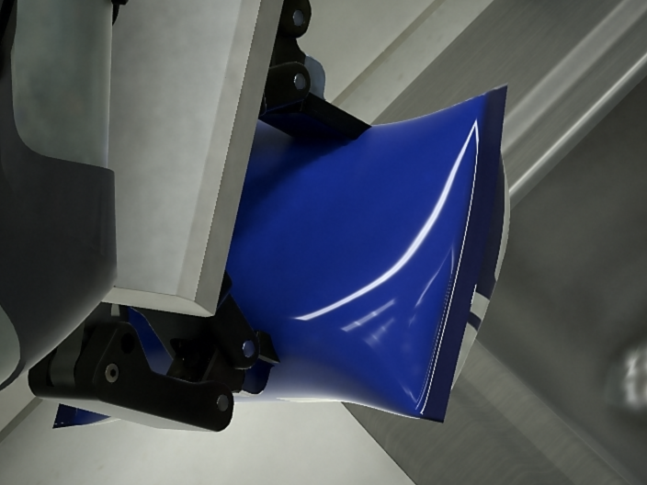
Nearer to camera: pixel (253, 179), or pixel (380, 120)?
Pixel (253, 179)
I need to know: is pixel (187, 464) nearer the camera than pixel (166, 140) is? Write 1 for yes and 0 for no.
0
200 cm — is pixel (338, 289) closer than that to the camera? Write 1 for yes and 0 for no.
1
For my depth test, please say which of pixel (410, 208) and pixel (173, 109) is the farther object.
Pixel (410, 208)
